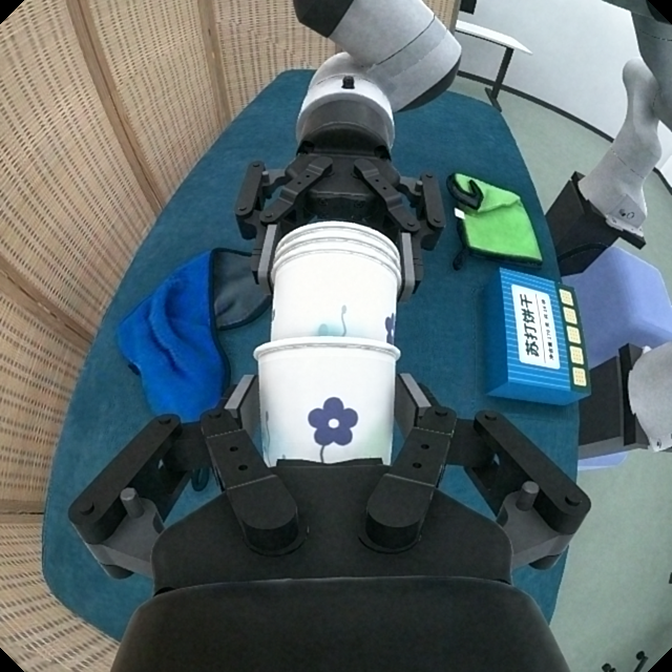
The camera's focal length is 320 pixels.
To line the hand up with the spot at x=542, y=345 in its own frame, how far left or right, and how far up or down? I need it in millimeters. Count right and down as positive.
[259, 32]
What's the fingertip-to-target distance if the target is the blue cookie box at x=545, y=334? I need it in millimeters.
319
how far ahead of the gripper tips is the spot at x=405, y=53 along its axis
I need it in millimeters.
114
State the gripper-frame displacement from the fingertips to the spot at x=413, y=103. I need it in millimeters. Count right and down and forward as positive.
[89, -227, 166]
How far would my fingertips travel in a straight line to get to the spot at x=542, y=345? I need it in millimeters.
305
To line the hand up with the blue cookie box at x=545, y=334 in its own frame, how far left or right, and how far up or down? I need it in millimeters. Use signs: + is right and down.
[269, 20]
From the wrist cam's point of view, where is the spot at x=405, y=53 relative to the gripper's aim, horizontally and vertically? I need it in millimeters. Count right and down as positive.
[70, -256]
